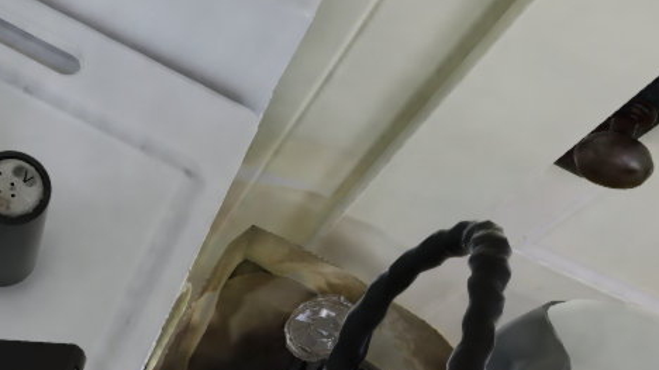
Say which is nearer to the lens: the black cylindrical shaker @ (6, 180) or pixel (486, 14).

The black cylindrical shaker @ (6, 180)

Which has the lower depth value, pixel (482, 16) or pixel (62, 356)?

Pixel (62, 356)

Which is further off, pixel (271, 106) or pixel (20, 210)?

Pixel (271, 106)

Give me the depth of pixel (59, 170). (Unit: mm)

Around 726 mm

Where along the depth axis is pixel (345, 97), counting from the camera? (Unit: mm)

Around 928 mm

